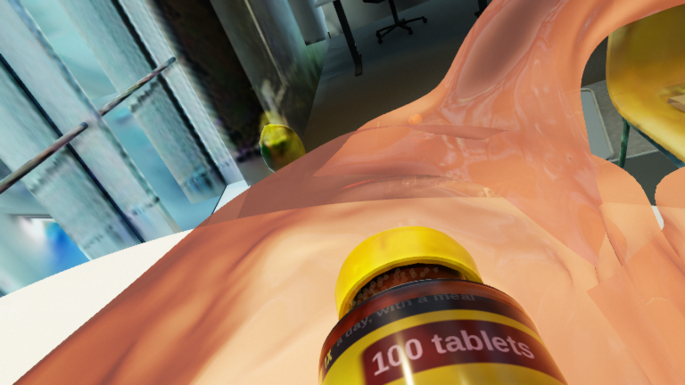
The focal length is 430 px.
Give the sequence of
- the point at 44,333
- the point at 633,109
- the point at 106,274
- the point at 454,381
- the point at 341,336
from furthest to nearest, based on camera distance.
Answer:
the point at 633,109
the point at 106,274
the point at 44,333
the point at 341,336
the point at 454,381

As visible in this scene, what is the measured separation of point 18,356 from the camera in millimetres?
225

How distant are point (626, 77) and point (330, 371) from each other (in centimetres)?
88.6

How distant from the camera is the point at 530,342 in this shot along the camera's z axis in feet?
0.26

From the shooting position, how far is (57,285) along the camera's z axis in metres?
0.28

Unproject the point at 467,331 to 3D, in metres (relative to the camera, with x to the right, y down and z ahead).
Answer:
(0.022, 0.024, 0.076)

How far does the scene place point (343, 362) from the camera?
0.08 metres

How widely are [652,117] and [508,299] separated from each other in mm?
810

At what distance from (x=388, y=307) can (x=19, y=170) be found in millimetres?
1714

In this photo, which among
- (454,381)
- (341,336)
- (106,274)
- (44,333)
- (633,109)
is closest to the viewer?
(454,381)

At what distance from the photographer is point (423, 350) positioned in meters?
0.07

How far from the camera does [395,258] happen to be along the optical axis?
0.10m

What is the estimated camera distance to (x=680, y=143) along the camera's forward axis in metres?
0.64

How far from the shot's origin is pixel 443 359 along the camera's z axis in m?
0.07

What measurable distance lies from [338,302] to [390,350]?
3.7 cm

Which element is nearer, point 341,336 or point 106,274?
point 341,336

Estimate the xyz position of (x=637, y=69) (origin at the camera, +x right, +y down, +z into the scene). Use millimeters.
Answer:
(524, -219, 768)

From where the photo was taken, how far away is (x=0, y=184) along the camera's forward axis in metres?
1.34

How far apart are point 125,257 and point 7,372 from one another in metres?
0.08

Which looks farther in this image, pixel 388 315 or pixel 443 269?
pixel 443 269

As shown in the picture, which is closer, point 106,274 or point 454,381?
point 454,381

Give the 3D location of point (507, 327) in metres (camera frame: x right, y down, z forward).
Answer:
(0.030, 0.025, 0.079)
